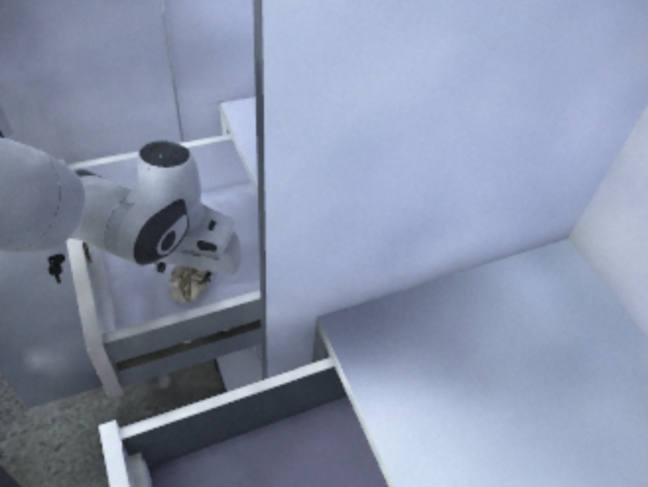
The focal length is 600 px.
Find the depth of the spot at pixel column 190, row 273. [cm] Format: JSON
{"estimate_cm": 112.4}
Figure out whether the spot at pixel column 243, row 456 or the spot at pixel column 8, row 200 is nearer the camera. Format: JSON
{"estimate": "spot at pixel column 8, row 200"}
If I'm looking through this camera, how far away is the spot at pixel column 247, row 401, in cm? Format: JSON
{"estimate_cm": 88.3}
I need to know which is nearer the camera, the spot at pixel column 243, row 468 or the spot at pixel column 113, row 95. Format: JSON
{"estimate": "spot at pixel column 243, row 468"}
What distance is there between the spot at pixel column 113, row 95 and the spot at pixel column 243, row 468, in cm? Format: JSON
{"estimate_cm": 68.8}
